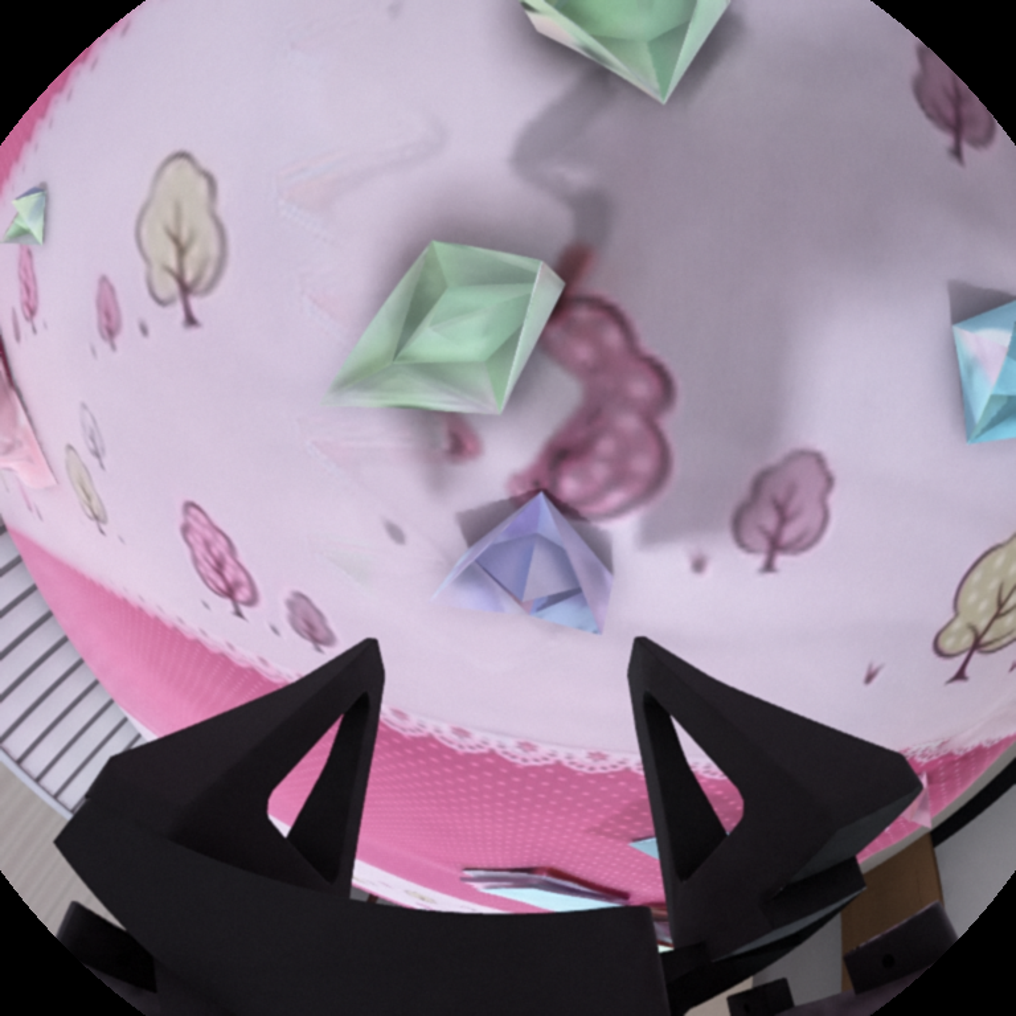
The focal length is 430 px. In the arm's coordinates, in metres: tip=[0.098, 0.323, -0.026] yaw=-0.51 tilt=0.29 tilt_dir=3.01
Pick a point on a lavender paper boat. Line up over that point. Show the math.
Lavender paper boat: at (566, 585)
Where the gripper would land: (528, 598)
Gap right in the image ≈ 0.011 m
Gap up in the image ≈ 0.001 m
Image right, in the arm's axes = (cos(yaw), sin(yaw)) = (cos(-0.51), sin(-0.51)) = (0.873, -0.488)
Image up, in the arm's axes = (-sin(yaw), cos(yaw)) = (0.488, 0.873)
Move = gap right · image right + gap up · image up = 0.011 · (0.873, -0.488) + 0.001 · (0.488, 0.873) = (0.010, -0.004) m
New position = tip + move = (0.098, 0.323) + (0.010, -0.004) = (0.108, 0.319) m
Length of the move = √(0.010² + (-0.004)²) = 0.011 m
Lined up before the move (within 0.02 m)? 0.011 < 0.02, so yes
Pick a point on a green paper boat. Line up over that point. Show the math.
Green paper boat: at (431, 355)
Where the gripper would land: (528, 598)
Gap right in the image ≈ -0.029 m
Gap up in the image ≈ 0.071 m
Image right, in the arm's axes = (cos(yaw), sin(yaw)) = (cos(-0.51), sin(-0.51)) = (0.873, -0.488)
Image up, in the arm's axes = (-sin(yaw), cos(yaw)) = (0.488, 0.873)
Move = gap right · image right + gap up · image up = -0.029 · (0.873, -0.488) + 0.071 · (0.488, 0.873) = (0.009, 0.076) m
New position = tip + move = (0.098, 0.323) + (0.009, 0.076) = (0.107, 0.399) m
Length of the move = √(0.009² + 0.076²) = 0.077 m
Lined up before the move (within 0.02 m)? 0.077 ≥ 0.02, so no
